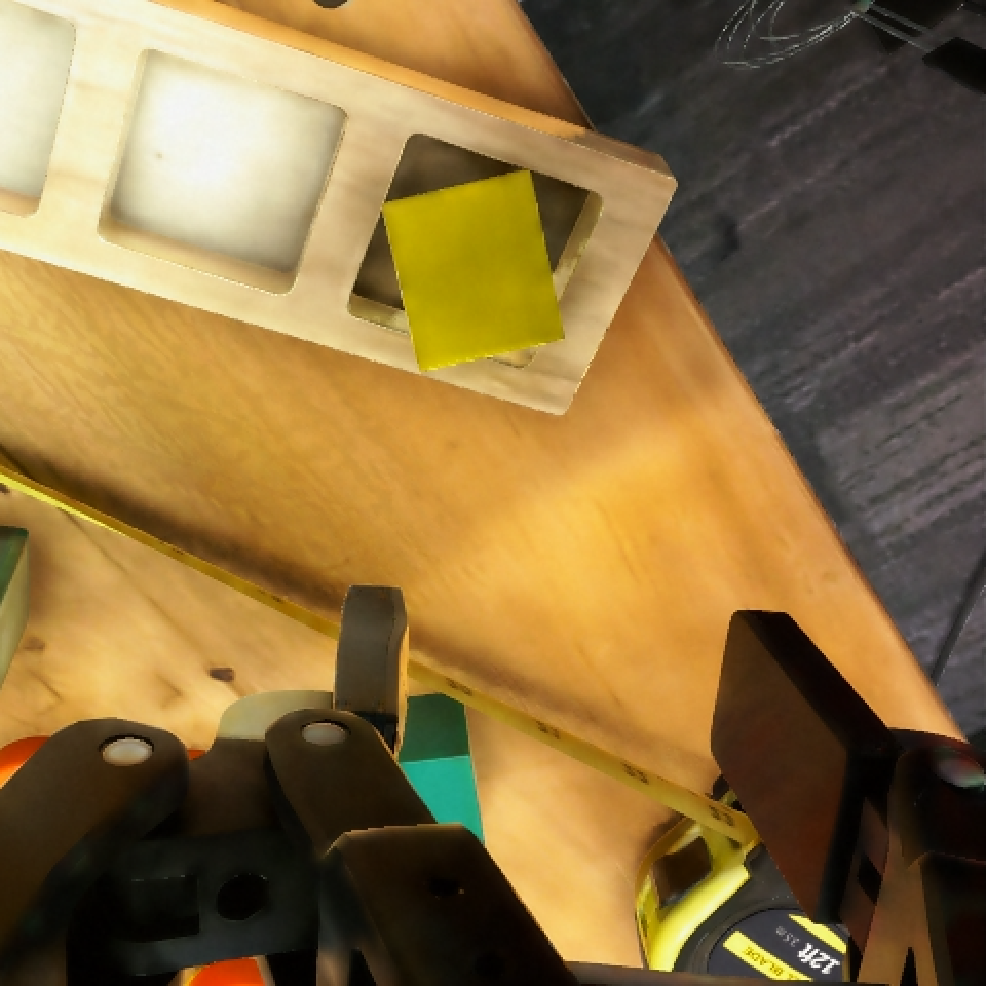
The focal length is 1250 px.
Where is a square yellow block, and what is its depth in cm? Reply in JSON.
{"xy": [489, 231], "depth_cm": 23.1}
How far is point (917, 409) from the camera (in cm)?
123.9
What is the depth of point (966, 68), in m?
0.52
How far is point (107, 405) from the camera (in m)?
0.28
